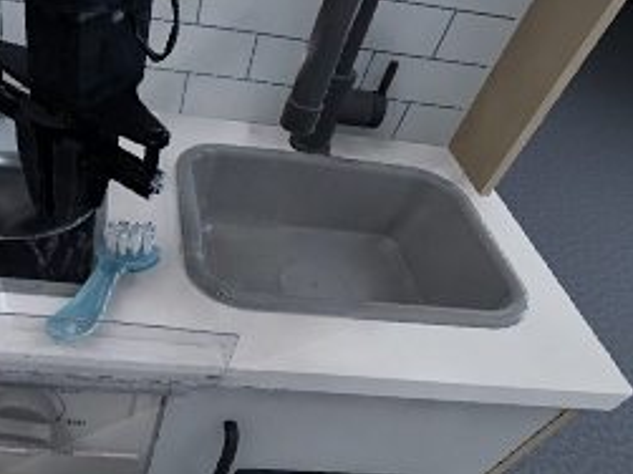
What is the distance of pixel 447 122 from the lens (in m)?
0.585

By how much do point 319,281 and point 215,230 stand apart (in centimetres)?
9.9

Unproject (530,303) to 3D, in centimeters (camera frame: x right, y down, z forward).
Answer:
(13.8, 5.3, 44.7)

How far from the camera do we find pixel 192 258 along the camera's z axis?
14.11 inches

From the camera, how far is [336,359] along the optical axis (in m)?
0.341

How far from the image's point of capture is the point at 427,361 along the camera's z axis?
0.366 metres

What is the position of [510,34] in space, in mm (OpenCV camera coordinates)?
(137, -152, 546)

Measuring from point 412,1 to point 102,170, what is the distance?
34.0 centimetres

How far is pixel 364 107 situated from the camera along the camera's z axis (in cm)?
50.6

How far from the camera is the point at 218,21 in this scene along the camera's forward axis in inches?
18.47

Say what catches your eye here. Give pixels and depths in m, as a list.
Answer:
- light blue brush (94, 298): 0.303 m

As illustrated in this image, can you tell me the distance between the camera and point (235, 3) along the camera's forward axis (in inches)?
18.32

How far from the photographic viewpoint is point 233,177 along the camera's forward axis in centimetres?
48.9
